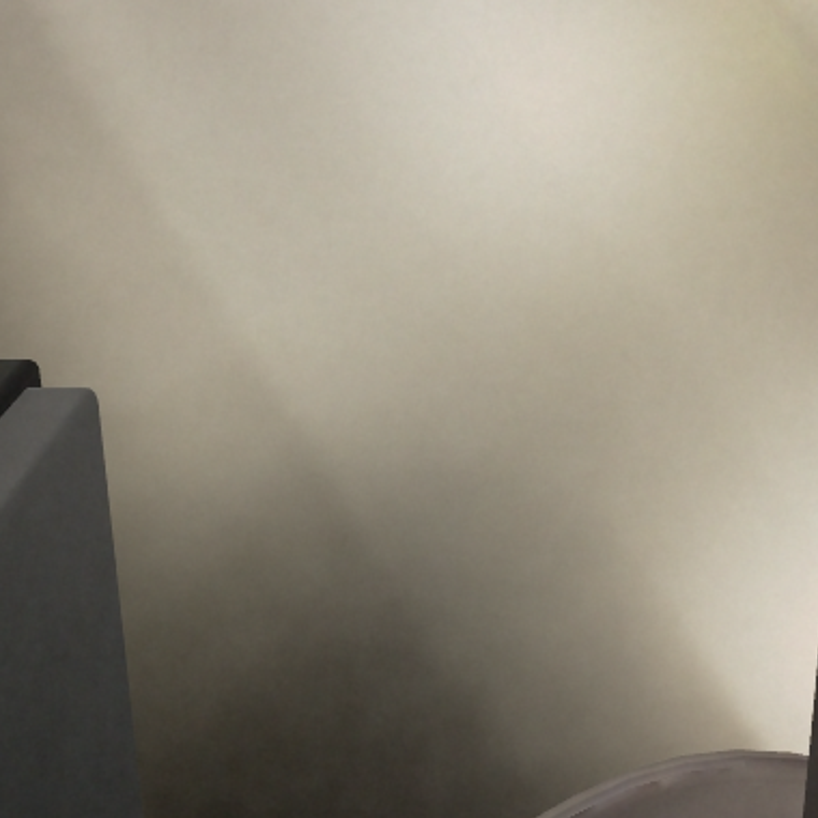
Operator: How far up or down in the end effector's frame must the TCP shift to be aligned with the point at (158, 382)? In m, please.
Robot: Down by 0.07m
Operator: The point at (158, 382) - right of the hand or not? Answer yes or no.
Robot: No
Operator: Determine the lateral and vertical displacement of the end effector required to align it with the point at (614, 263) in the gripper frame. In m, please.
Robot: Right by 0.03m, down by 0.04m
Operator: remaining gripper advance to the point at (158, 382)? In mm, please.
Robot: 214mm
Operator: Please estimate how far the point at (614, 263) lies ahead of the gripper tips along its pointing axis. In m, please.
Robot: 0.22m
